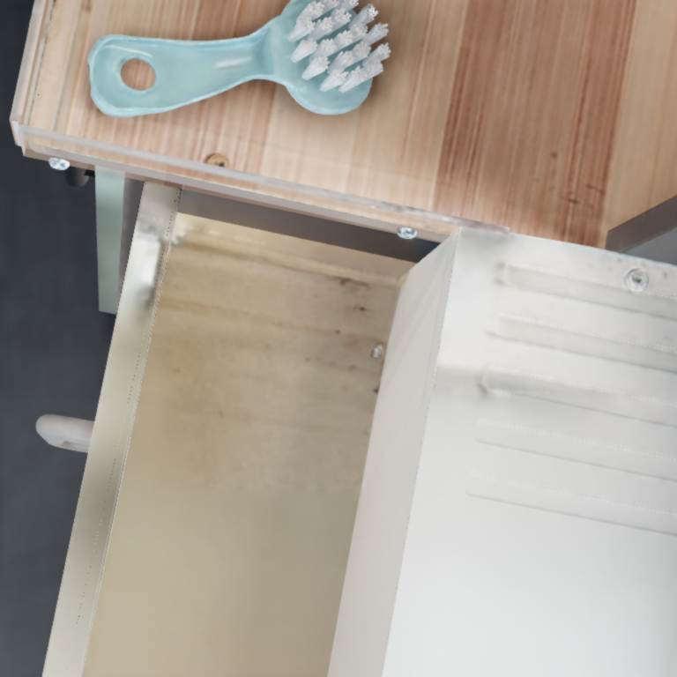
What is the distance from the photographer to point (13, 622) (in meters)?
0.956

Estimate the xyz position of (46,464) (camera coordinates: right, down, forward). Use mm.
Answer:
(-195, 84, 970)

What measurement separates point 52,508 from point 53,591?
5.5cm

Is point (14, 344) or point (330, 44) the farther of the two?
point (14, 344)

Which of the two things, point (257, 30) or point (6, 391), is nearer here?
point (257, 30)

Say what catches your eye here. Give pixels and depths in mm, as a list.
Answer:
- blue brush (336, 78): 465 mm
- open drawer (108, 456): 544 mm

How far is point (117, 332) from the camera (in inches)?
21.63

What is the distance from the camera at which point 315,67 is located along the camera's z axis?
0.464 metres

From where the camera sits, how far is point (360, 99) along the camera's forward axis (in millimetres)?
483

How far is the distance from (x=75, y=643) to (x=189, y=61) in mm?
215

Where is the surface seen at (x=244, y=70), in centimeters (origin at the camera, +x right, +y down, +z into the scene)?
(-3.1, -8.8, 47.9)

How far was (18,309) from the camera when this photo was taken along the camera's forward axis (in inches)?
38.52

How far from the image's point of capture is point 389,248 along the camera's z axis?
55.3cm

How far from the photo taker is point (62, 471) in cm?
97.2

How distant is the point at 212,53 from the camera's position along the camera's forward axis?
48.2 cm

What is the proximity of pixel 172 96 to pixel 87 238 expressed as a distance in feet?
1.715

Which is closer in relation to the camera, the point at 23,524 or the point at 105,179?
the point at 105,179
